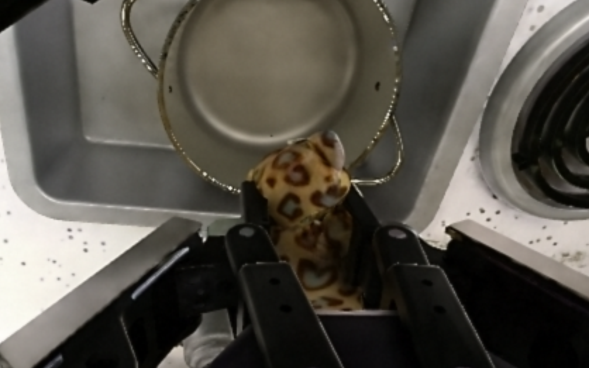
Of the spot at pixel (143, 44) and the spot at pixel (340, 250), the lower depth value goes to the spot at pixel (340, 250).
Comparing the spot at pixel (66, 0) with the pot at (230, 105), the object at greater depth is the pot at (230, 105).
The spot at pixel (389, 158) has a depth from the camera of 0.315 m.
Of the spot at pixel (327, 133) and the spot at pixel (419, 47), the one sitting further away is the spot at pixel (419, 47).
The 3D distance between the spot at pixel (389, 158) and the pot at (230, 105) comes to 0.112 m.
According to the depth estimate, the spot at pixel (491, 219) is 0.302 m from the camera.
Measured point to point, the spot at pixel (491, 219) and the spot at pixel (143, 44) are 0.244 m apart.
